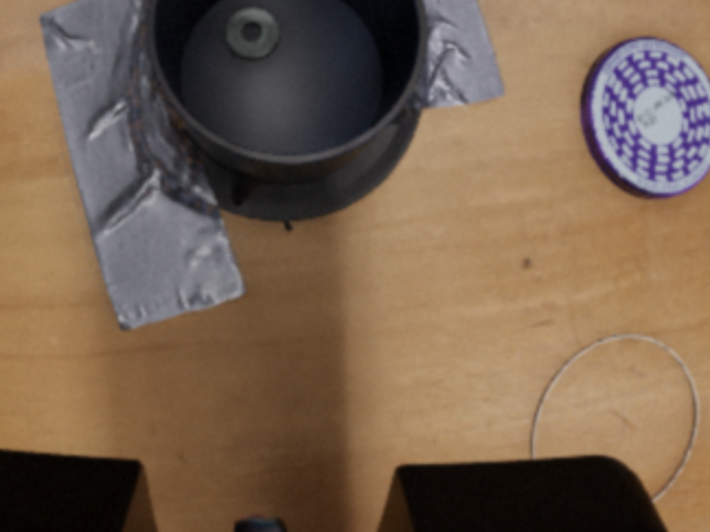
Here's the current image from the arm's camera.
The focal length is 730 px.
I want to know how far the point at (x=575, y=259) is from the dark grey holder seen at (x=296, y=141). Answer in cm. 11.8
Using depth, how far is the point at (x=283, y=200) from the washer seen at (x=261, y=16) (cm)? 6.8
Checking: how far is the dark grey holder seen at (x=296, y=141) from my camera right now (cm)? 25.8
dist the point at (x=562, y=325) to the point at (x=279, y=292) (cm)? 11.1
